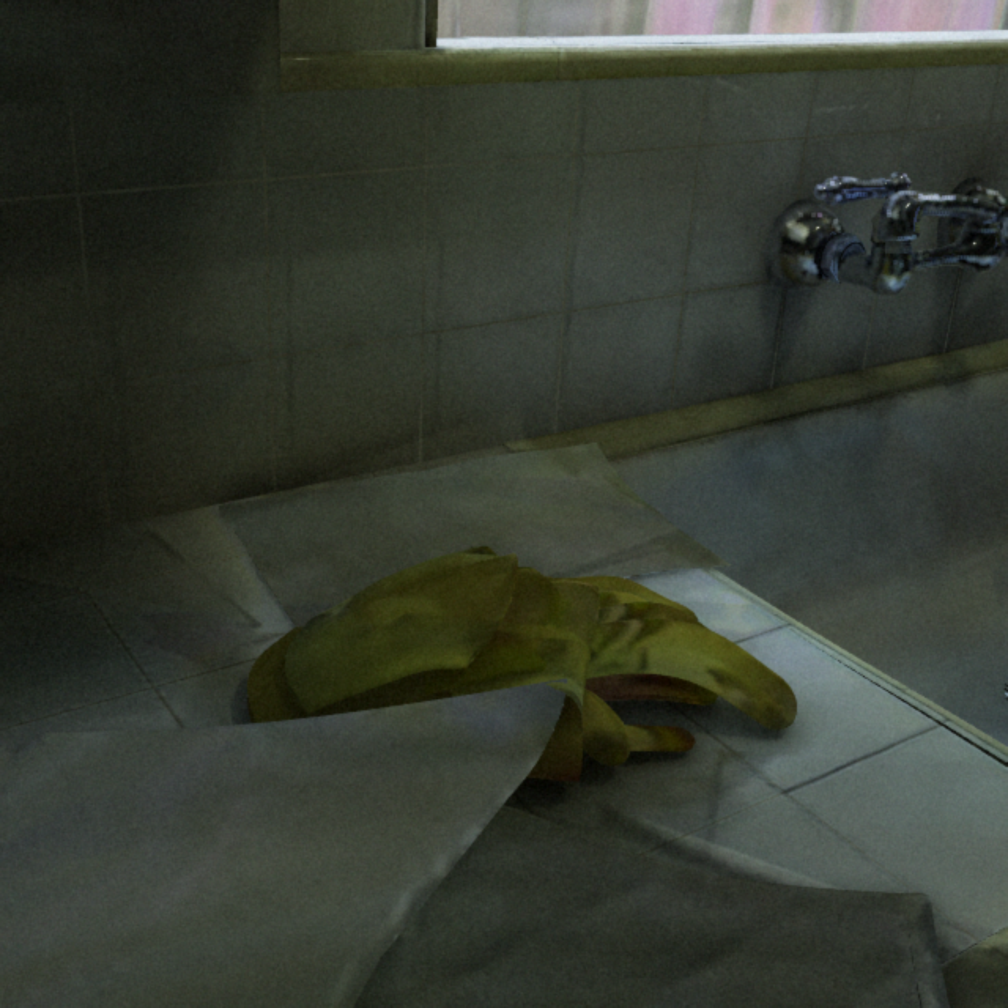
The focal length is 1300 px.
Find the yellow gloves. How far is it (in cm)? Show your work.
Position in the image: (646, 635)
Endpoints: (307, 622), (795, 719)
Span in pixels = sqrt((795 - 307)**2 + (719 - 622)**2) = 498 px
Real span ~ 24.3 cm
Depth = focal length * real span / span in pixels = 1300 * 24.3 / 498 = 63.4 cm
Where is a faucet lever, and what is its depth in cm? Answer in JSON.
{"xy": [856, 191], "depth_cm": 91.9}
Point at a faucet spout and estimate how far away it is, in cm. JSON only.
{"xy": [906, 218], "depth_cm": 89.3}
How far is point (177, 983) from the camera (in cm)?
43.4
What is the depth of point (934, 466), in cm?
117.9
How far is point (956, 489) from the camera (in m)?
1.199
